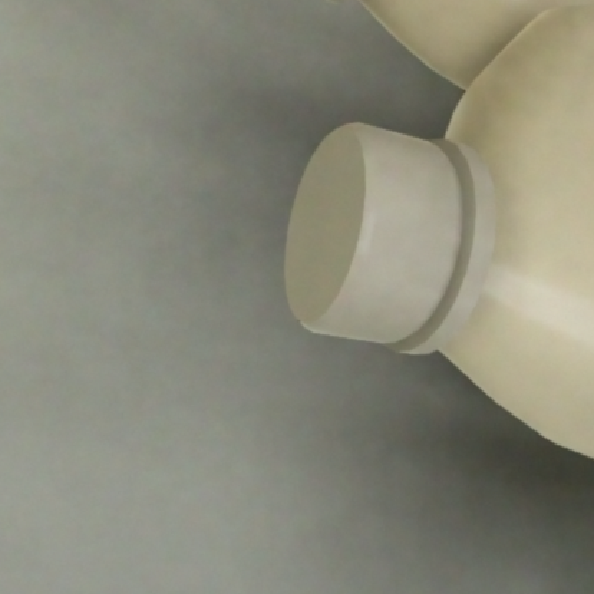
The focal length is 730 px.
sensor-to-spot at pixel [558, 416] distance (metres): 0.152
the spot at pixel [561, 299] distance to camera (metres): 0.140
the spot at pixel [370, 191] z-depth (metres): 0.130
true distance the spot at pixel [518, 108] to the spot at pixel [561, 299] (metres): 0.047
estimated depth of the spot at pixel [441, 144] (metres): 0.150
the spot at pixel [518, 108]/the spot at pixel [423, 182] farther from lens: spot at pixel [518, 108]
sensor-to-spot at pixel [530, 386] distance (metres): 0.148
